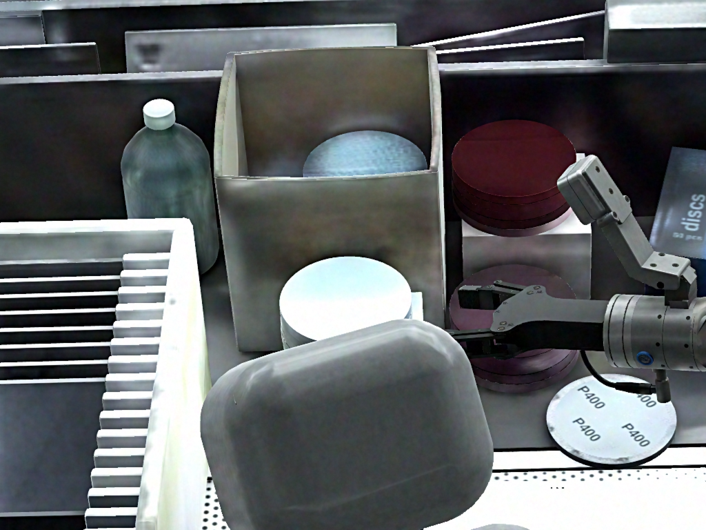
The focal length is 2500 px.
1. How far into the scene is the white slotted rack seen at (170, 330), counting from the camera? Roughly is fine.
2.2 meters
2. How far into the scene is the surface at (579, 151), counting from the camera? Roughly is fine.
2.6 meters
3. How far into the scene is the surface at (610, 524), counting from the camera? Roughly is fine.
2.2 meters
